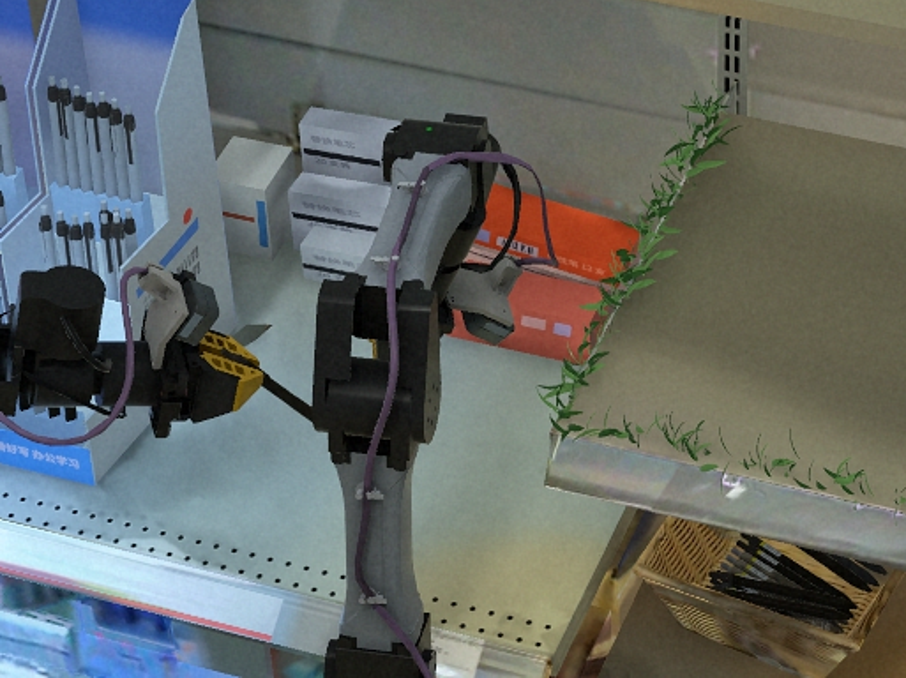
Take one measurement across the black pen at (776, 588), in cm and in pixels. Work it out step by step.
Actual span ~ 14.5 cm
Opposite edges: (708, 573), (858, 607)
Span in the image = sqrt((858 - 708)**2 + (607 - 573)**2) = 154 px
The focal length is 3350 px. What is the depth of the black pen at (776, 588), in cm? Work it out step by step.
Depth = focal length * actual span / span in the image = 3350 * 14.5 / 154 = 315.4 cm
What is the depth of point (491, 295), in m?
2.926
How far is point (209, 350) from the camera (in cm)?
290.7
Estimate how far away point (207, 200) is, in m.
3.150
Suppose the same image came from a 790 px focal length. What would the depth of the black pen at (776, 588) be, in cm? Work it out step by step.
Depth = focal length * actual span / span in the image = 790 * 14.5 / 154 = 74.4 cm
